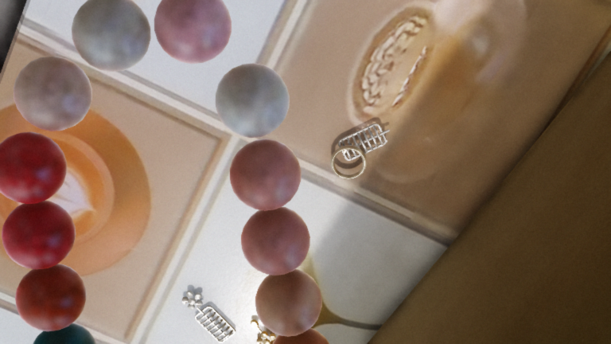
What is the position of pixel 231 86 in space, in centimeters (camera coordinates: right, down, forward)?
(-0.9, -1.0, 8.5)

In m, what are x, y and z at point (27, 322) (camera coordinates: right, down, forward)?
(-0.037, 0.020, 0.096)

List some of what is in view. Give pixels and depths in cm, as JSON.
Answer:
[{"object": "multicolour bead bracelet", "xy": [27, 239], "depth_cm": 9.1}, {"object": "gold flower earring", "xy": [262, 335], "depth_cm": 28.0}, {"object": "small gold ring", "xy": [352, 177], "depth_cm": 25.5}, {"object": "silver hair clip", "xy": [352, 136], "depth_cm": 25.3}]

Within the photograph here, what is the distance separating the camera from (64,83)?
0.085m

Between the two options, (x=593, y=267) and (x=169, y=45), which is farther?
(x=593, y=267)

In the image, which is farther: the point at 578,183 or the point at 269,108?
the point at 578,183

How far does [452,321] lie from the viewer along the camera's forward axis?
232 mm

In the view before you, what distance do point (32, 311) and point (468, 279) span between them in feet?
0.563

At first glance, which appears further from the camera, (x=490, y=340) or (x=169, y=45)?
(x=490, y=340)

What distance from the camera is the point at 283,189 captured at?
0.089 metres

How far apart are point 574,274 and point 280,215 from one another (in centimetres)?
12.1

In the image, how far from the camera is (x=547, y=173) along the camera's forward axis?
234 millimetres

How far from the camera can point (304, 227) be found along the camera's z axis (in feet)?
0.309

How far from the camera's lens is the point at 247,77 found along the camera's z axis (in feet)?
0.280

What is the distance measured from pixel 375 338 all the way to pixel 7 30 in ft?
1.234

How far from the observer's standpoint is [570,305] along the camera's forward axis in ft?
0.589

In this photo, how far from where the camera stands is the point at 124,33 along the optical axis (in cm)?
8.3

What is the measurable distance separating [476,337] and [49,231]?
15.2 centimetres
